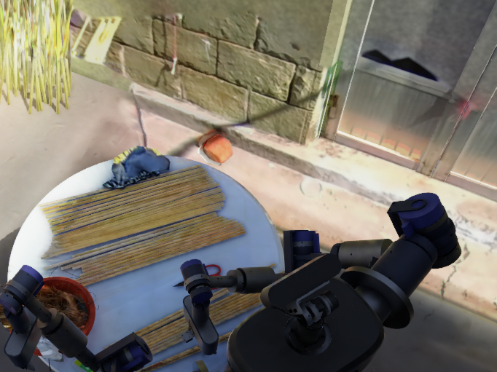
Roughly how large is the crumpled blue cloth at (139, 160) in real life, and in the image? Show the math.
True span ~ 19.0 cm
Opposite edges: (111, 168), (162, 155)
Span in the image = sqrt((162 - 111)**2 + (168 - 155)**2) = 53 px
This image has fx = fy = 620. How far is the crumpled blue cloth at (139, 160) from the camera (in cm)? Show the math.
Distance = focal length * true span / span in the image = 620 * 19.0 / 53 = 222.3 cm
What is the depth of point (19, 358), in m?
1.543
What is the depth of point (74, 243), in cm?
207.9
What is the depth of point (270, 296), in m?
1.099
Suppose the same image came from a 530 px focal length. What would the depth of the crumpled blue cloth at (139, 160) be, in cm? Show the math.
Distance = focal length * true span / span in the image = 530 * 19.0 / 53 = 190.0 cm
